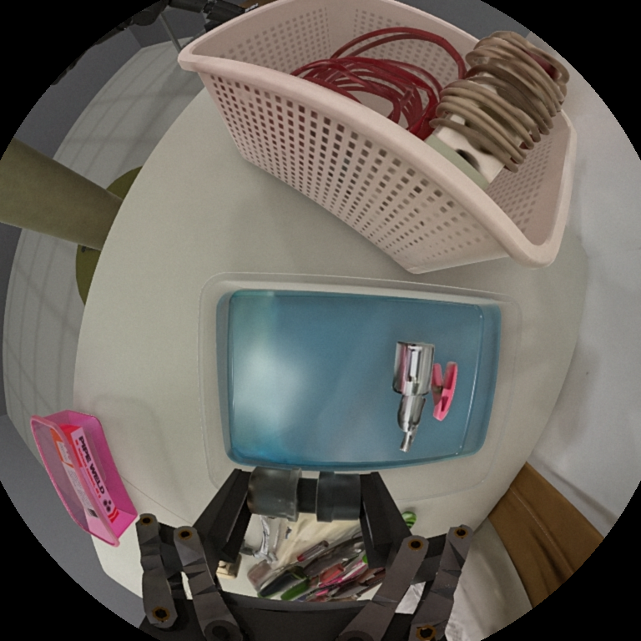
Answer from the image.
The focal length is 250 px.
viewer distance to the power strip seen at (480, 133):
10.6 centimeters
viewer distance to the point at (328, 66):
13.7 centimeters
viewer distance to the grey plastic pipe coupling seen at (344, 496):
10.4 centimeters
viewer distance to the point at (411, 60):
13.4 centimeters
